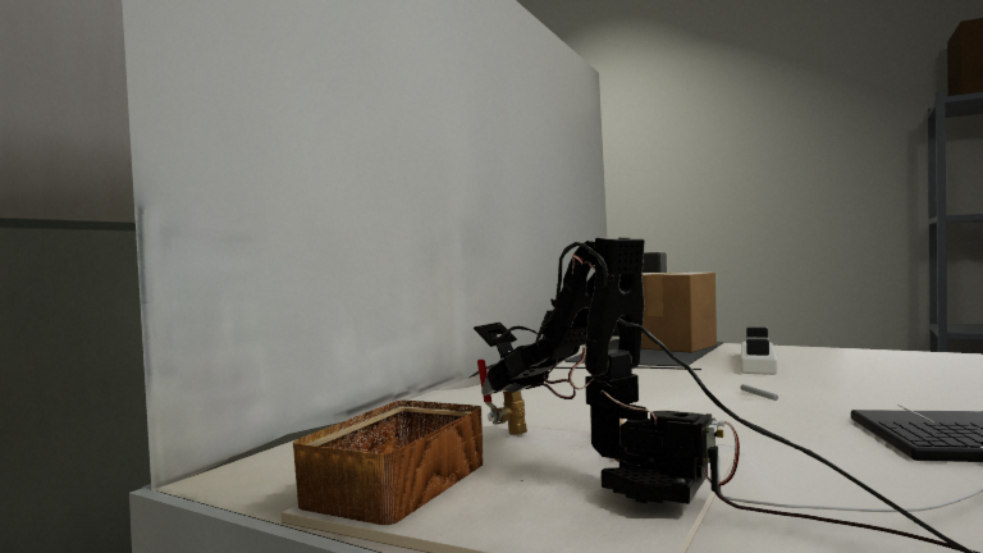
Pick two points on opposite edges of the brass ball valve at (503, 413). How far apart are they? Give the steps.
True span: about 5.4 cm
Edges: (487, 417), (524, 410)
Apparent span = sqrt((524 - 487)^2 + (417 - 410)^2) = 38 px
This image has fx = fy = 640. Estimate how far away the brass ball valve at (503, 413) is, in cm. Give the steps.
Distance from the camera = focal length * true span / apparent span = 640 * 5.4 / 38 = 90.9 cm
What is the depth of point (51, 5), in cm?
173.9
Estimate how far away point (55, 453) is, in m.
1.74
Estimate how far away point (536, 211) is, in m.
1.87
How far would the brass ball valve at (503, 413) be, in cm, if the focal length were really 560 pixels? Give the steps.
Distance from the camera = focal length * true span / apparent span = 560 * 5.4 / 38 = 79.6 cm
